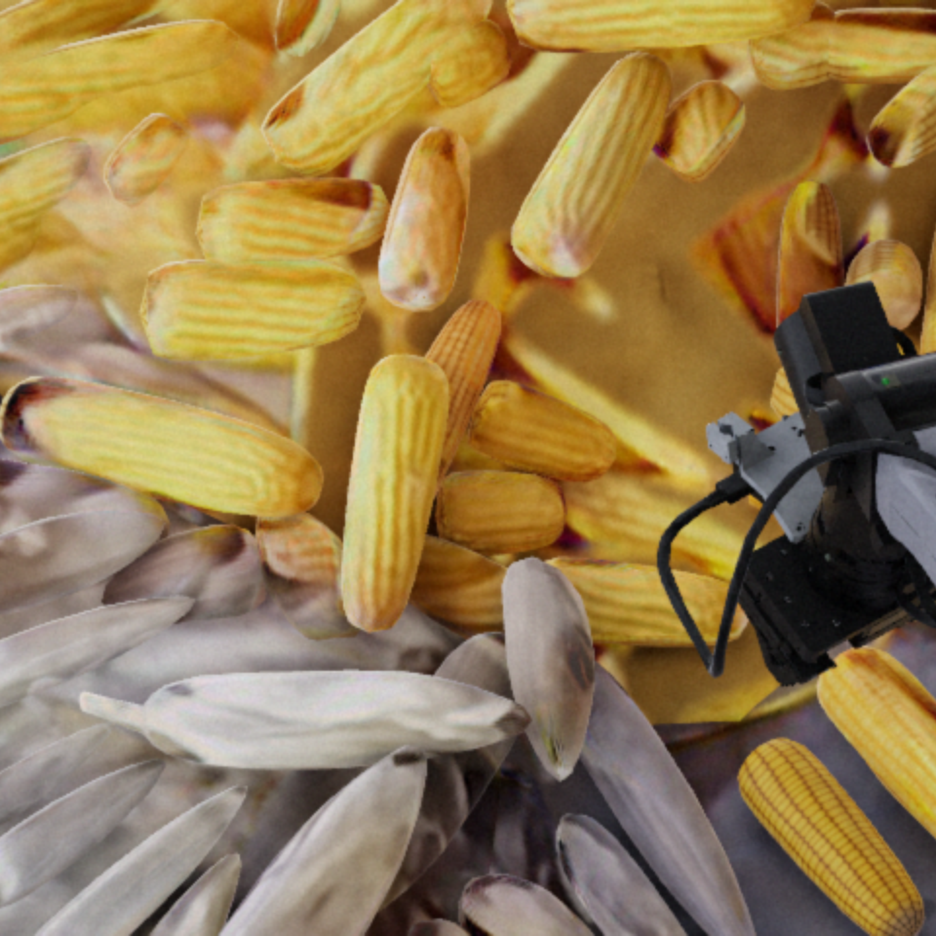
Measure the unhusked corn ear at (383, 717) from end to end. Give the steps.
Actual span ≈ 23.1 cm
Edges: (123, 725), (528, 714)
Span in the image = √((528 - 123)² + (725 - 714)²) = 405 px
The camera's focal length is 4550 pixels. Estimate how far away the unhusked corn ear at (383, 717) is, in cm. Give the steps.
Distance = focal length · actual span / span in the image = 4550 · 23.1 / 405 = 259.5 cm
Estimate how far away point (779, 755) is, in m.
2.54
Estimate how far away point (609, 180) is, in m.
2.67
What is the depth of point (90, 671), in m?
2.64
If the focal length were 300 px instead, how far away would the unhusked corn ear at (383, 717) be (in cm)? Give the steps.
Distance = focal length · actual span / span in the image = 300 · 23.1 / 405 = 17.1 cm
